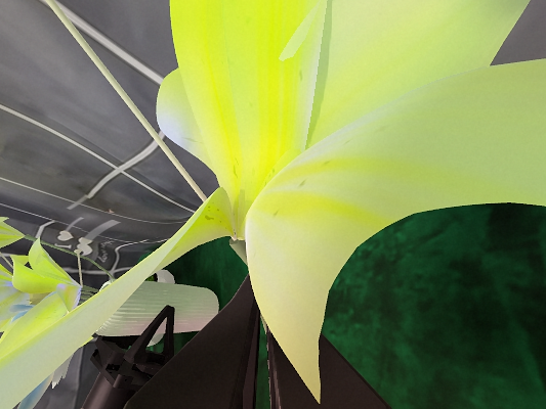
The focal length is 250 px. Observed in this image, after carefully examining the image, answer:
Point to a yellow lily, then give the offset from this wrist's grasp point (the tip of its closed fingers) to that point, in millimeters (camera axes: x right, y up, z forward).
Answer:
(428, 127), offset (18, 40, -97)

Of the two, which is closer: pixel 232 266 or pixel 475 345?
pixel 475 345

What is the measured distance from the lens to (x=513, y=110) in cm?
1.8

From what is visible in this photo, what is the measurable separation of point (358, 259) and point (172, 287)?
0.278 m

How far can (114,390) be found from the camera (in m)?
0.306

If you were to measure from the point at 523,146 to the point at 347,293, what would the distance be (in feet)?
1.078

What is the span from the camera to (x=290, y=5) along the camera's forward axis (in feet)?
0.151

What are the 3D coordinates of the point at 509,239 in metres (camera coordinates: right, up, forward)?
(0.214, -0.032, 0.244)

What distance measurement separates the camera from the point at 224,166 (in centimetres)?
7.4

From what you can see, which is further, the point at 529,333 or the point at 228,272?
the point at 228,272

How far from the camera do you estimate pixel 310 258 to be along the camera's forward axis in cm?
2.0

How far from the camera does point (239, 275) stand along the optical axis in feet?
1.421

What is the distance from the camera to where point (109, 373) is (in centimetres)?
30.3

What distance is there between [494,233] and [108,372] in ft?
1.508

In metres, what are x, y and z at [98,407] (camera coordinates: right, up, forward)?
(-0.216, -0.251, 0.296)

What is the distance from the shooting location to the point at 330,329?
314mm

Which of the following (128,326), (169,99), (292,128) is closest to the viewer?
(292,128)

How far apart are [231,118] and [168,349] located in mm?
376
